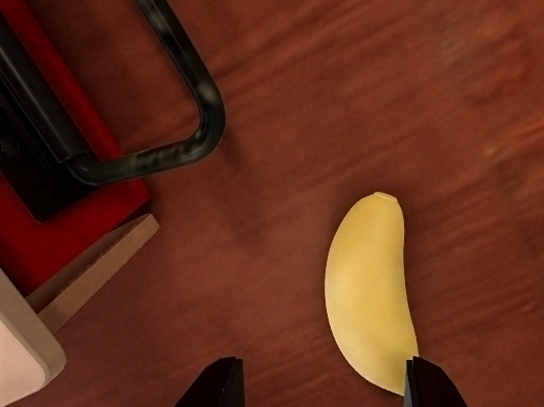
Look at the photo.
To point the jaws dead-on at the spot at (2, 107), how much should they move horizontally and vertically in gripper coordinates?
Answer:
Left: 9.7 cm and up: 8.9 cm
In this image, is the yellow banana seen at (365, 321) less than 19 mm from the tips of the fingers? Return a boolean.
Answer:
False
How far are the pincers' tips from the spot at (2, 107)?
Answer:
~13.2 cm
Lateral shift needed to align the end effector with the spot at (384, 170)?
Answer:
Right: 2.5 cm
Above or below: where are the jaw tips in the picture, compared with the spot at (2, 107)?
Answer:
Below
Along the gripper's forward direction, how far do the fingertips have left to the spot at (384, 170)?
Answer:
~5.9 cm
